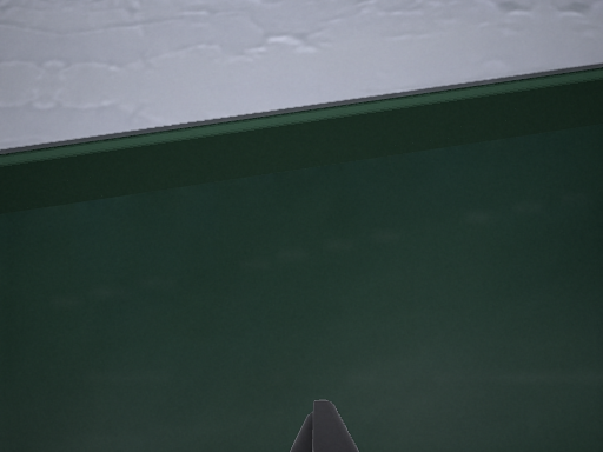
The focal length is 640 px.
Measured from the camera, the spot at (310, 425) is 10 centimetres away.
The depth of the spot at (319, 430) is 9 centimetres.
The distance of the spot at (319, 430) from the spot at (310, 425) is about 1 centimetre.
